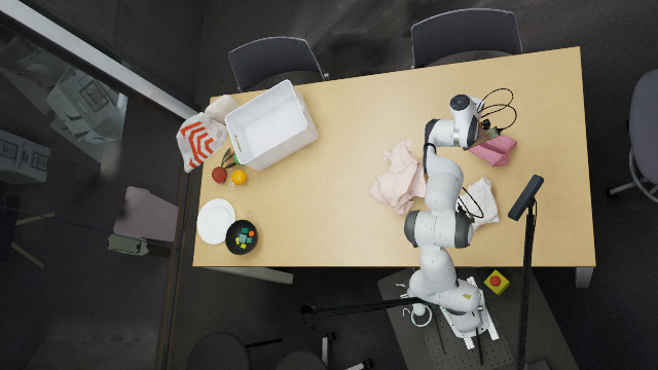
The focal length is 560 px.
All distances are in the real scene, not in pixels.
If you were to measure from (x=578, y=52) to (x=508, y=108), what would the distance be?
35.6cm

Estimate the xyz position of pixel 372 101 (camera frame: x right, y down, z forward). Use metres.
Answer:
(0.206, -0.394, 2.651)

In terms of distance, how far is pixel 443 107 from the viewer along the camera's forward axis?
2506 mm

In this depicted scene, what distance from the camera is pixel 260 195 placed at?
2762 mm

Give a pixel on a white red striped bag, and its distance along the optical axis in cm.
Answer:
[193, 132], 284.8 cm

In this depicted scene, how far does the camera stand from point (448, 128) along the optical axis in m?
1.97

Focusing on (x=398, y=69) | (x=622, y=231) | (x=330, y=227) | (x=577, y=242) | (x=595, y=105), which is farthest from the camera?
(x=398, y=69)

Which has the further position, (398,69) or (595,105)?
(398,69)

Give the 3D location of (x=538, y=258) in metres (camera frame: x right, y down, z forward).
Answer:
(0.816, 0.287, 2.197)

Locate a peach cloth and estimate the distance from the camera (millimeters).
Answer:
(392, 181), 2406 millimeters

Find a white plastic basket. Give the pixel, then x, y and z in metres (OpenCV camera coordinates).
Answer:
(279, 123), at (-0.250, -0.306, 2.821)

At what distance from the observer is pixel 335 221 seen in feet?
8.44

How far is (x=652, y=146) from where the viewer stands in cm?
233.5

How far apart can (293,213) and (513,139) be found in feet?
3.42

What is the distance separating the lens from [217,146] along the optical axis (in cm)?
292.8

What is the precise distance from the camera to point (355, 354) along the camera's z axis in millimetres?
3389

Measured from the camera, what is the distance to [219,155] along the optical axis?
2.92 meters

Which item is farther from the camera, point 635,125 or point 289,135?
point 289,135

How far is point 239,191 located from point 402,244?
0.89 meters

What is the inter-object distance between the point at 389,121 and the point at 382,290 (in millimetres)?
765

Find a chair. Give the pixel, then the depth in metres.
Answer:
(440, 42), 2.574 metres
